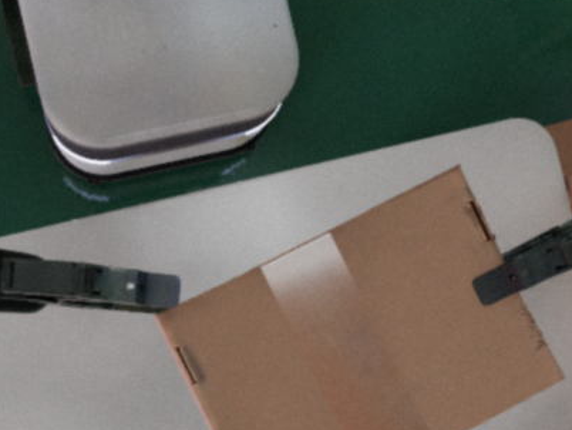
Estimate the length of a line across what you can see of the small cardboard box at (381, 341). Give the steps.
True size: about 21.6 cm
Opposite edges: (208, 428), (477, 294)
Size in the image = sqrt((477 - 208)^2 + (428 - 294)^2) = 301 px
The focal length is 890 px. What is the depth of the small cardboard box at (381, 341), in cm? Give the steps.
Depth = focal length * true size / size in the image = 890 * 21.6 / 301 = 63.9 cm
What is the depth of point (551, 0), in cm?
178.3
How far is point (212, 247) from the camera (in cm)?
107.7
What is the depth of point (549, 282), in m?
1.107
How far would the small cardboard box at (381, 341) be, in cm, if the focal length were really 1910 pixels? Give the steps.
Depth = focal length * true size / size in the image = 1910 * 21.6 / 301 = 137.1 cm
